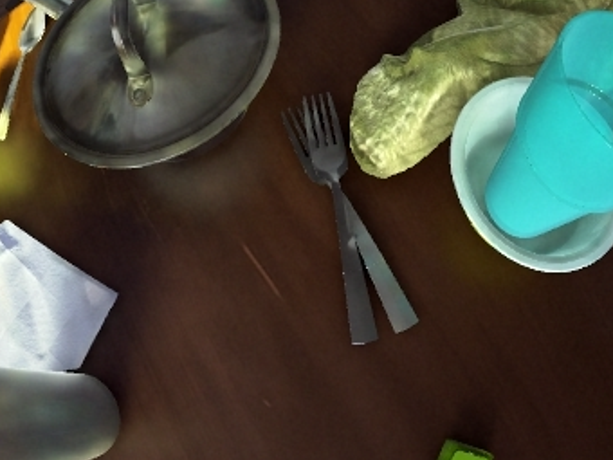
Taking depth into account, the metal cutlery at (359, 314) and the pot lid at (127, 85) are 221 millimeters apart.
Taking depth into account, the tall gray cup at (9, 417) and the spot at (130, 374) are 137 millimeters apart.
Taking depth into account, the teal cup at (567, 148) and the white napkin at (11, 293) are 407 millimeters apart.
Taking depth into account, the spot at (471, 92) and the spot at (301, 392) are 235 millimeters apart.
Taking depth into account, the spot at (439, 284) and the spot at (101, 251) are 260 millimeters apart.
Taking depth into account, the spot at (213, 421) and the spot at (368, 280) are 149 millimeters apart.
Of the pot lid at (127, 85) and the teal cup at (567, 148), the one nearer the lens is the teal cup.
